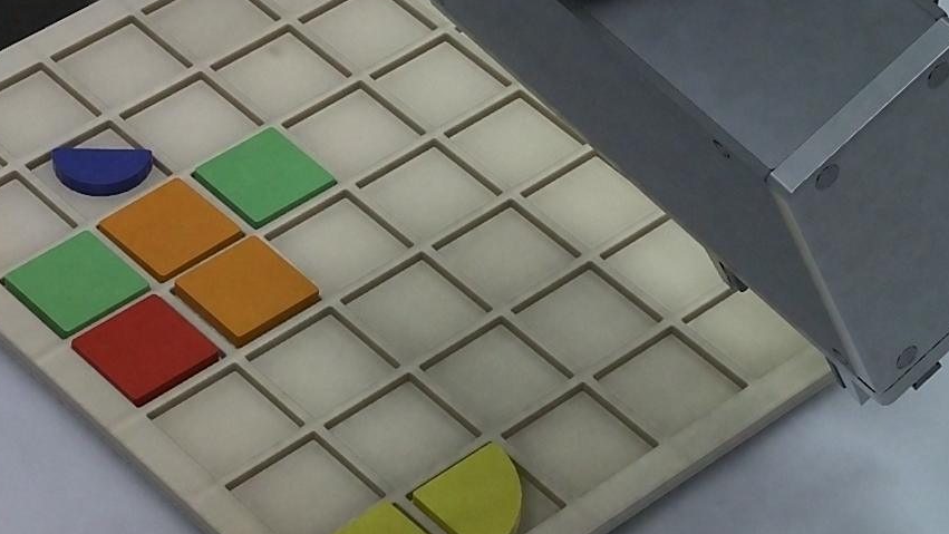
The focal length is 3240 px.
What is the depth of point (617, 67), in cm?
59.2
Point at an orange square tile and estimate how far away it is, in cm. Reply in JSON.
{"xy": [181, 242], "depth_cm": 80.0}
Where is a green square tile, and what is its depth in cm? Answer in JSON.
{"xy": [282, 174], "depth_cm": 81.8}
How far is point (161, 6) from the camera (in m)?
0.866
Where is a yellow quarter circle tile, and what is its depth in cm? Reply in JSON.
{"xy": [475, 487], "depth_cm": 75.0}
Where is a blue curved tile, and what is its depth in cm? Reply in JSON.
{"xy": [95, 172], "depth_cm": 81.6}
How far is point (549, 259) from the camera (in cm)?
80.8
